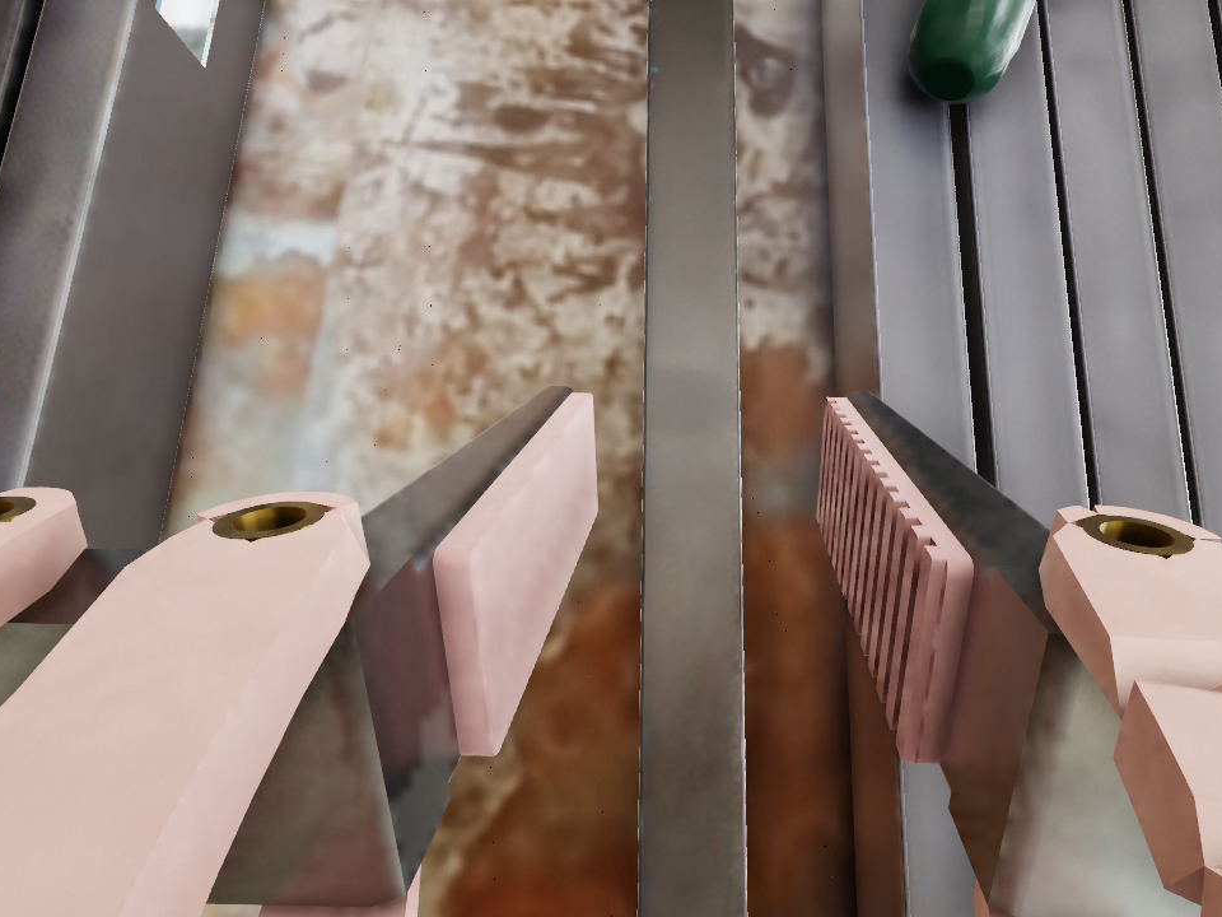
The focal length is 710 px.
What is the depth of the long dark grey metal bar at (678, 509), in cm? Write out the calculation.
Physical span ≈ 1.8 cm
Edges: (642, 509), (741, 509)
Apparent span = 741 − 642 = 99 px
Distance = focal length × physical span ÷ apparent span = 710 × 1.8 ÷ 99 = 12.9 cm
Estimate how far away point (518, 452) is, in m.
0.08
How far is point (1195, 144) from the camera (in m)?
0.15
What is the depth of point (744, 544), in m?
0.17
